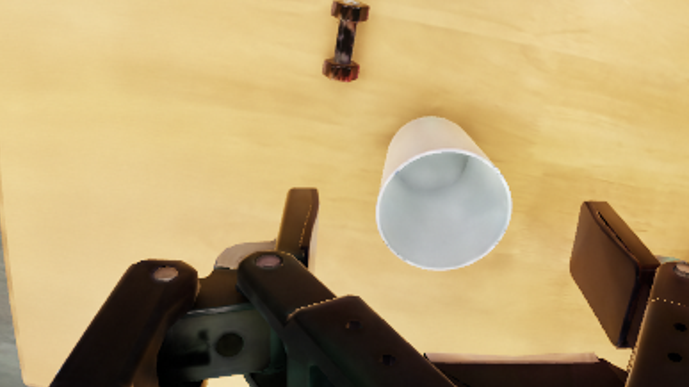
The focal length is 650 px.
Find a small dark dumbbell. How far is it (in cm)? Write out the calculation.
Position in the image: (344, 56)
Edges: (339, 81), (351, 0)
Apparent span = √((351 - 339)² + (81 - 0)²) = 82 px
Physical span ≈ 5.0 cm
Distance = focal length × physical span / apparent span = 650 × 5.0 / 82 = 39.6 cm
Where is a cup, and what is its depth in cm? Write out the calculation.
Position in the image: (437, 223)
Edges: (388, 150), (489, 252)
Apparent span = √((489 - 388)² + (252 - 150)²) = 144 px
Physical span ≈ 8.6 cm
Distance = focal length × physical span / apparent span = 650 × 8.6 / 144 = 38.8 cm
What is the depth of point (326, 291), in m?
0.110
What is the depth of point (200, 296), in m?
0.117
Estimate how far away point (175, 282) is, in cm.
11.1
